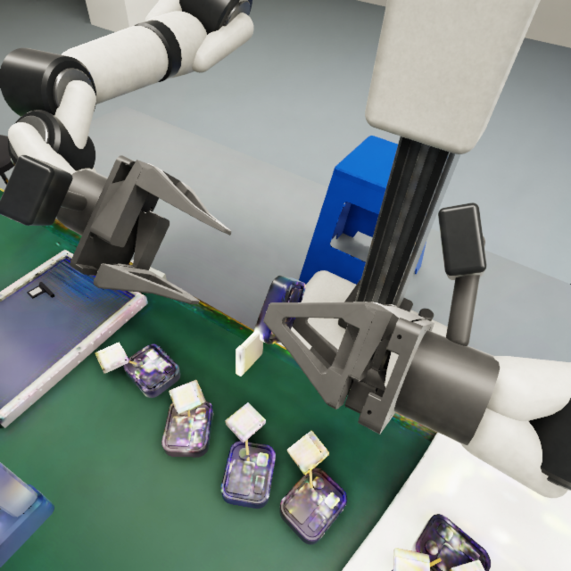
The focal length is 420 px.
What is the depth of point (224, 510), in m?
0.34
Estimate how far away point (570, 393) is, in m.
0.24
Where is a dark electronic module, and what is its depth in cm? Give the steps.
Location: (147, 366)
Endpoints: (108, 346), (174, 383)
Size in pixels = sqrt((174 - 108)**2 + (383 - 346)**2) = 76 px
Physical size ~ 7.8 cm
Depth = focal length * physical size / size in pixels = 420 * 7.8 / 76 = 43.1 cm
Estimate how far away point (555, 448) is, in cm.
24.1
